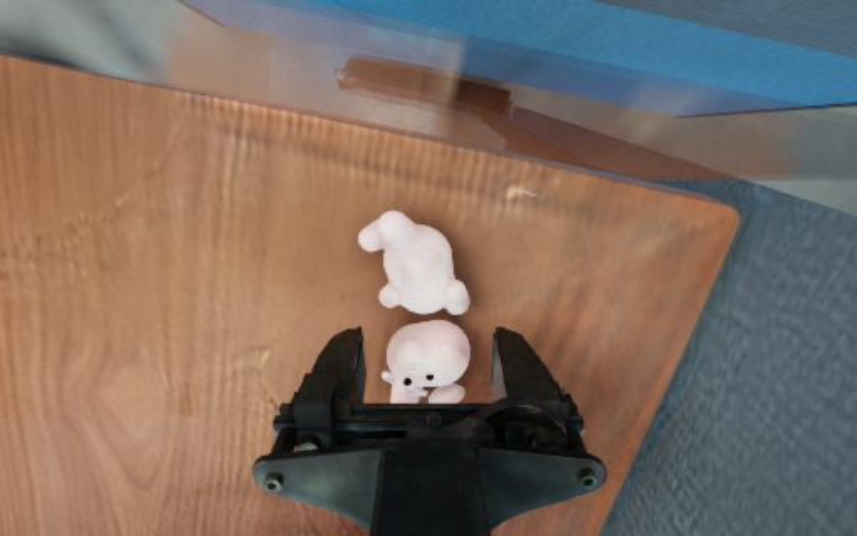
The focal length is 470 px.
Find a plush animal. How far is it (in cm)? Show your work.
Position in the image: (410, 263)
Endpoints: (388, 276), (451, 252)
Span in the image = √((451 - 388)² + (276 - 252)²) = 67 px
True span ≈ 2.9 cm
Distance = focal length × true span / span in the image = 470 × 2.9 / 67 = 20.3 cm
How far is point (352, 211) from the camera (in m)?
0.211
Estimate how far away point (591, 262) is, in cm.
22.2
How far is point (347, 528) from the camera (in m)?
0.287
